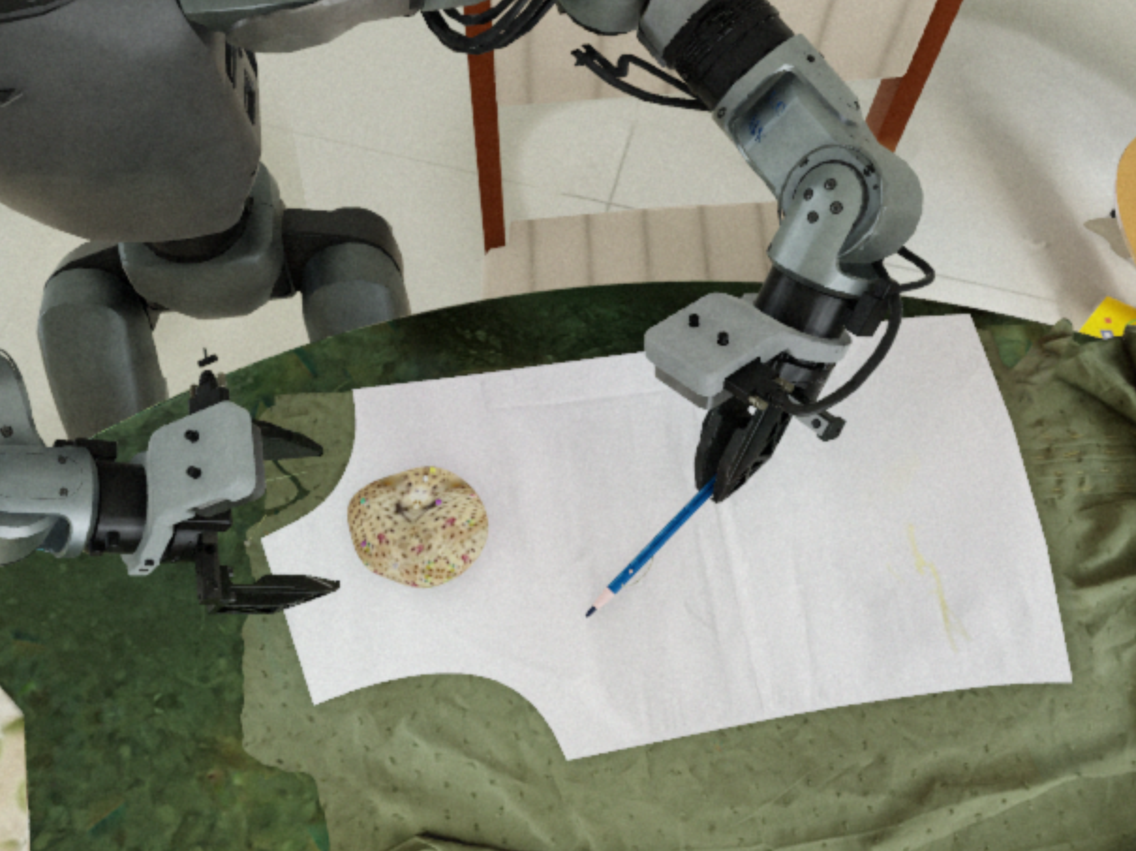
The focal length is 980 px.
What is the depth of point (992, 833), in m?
0.546
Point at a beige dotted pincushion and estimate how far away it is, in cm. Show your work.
Pixel: (406, 525)
Edges: (355, 548), (485, 509)
Apparent size = √((485 − 355)² + (548 − 509)²) = 136 px
Actual size ≈ 8.6 cm
Distance = focal length × actual size / apparent size = 980 × 8.6 / 136 = 62.0 cm
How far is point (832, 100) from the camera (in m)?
0.489
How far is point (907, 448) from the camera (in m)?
0.635
